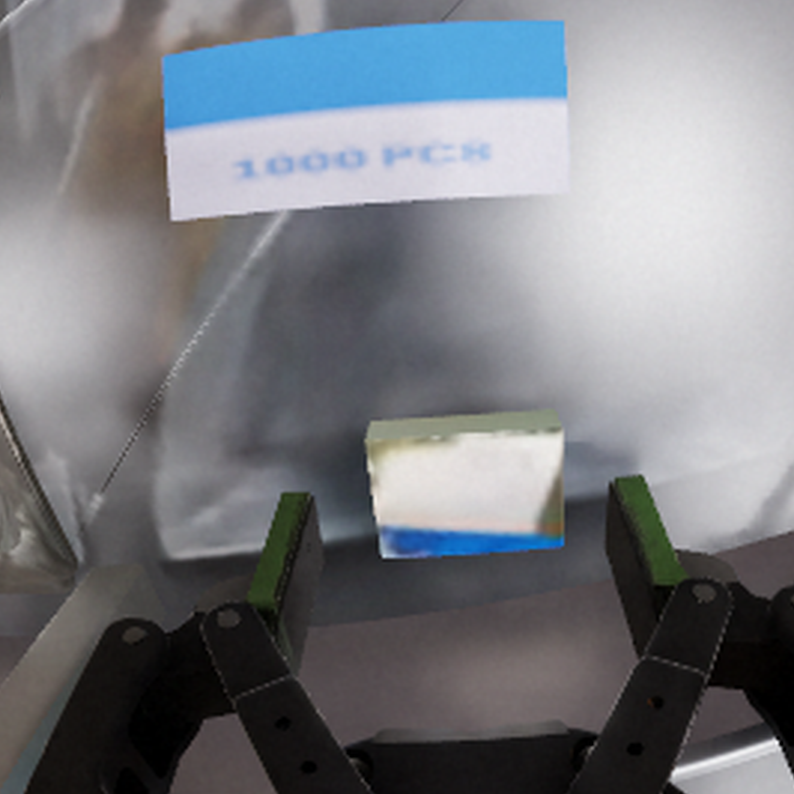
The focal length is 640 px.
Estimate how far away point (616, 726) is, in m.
0.079
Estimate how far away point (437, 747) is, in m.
0.083
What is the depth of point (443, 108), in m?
0.125
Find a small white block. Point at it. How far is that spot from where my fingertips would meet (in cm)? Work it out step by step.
Where the fingertips would meet: at (462, 504), depth ≈ 15.9 cm
Small white block: at (440, 476), depth ≈ 15.6 cm
Forward = object depth - fingertip depth = 15.6 - 15.9 = -0.3 cm
Right of the fingertips ≈ -0.5 cm
Down from the fingertips ≈ -0.8 cm
Straight-line distance = √(forward² + right² + down²) = √((-0.3)² + (-0.5)² + (-0.8)²) = 1.0 cm
